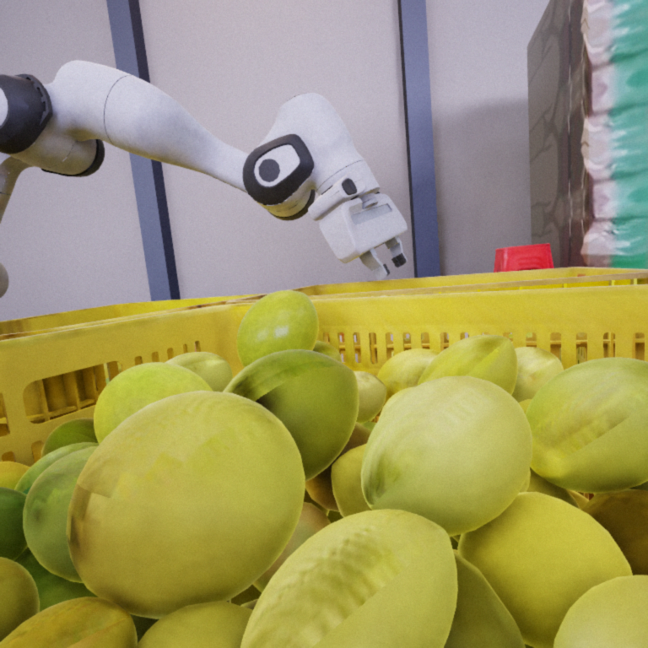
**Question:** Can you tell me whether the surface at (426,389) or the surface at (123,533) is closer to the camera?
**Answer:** The surface at (123,533)

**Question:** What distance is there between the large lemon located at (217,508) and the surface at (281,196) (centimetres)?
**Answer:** Around 53.9 cm

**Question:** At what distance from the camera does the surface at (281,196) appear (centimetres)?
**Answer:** Around 58.4 cm

